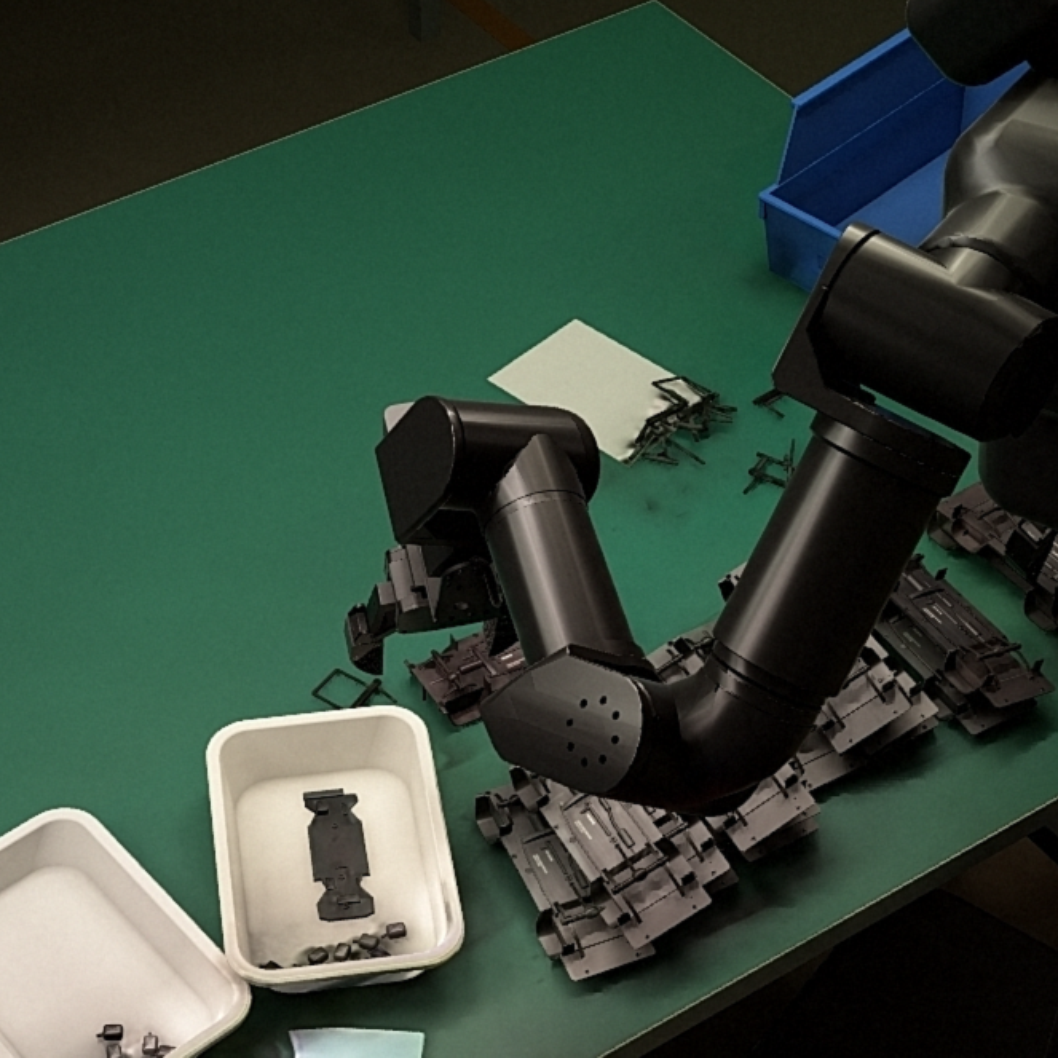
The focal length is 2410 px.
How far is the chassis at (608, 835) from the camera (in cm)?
195.1
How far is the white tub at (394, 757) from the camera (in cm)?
192.8
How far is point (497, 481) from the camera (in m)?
1.617
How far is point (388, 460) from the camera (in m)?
1.671
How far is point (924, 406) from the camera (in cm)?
140.7
